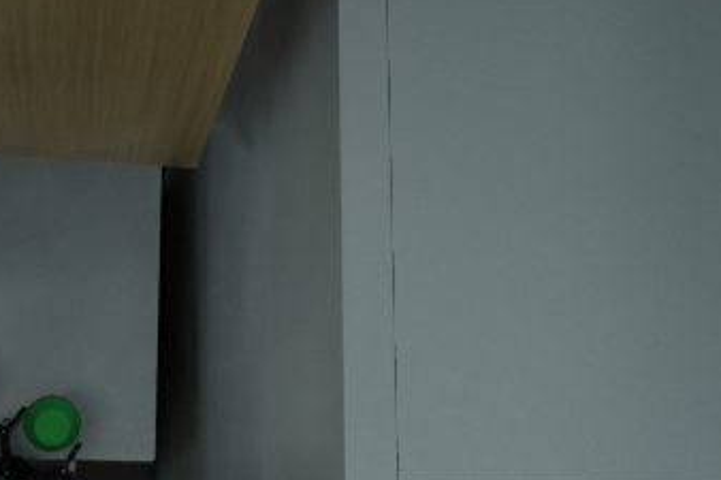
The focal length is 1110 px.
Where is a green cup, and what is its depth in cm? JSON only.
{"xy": [47, 421], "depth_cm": 159.8}
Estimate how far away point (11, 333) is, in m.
1.62
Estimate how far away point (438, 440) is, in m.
0.82
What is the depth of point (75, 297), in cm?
164.4
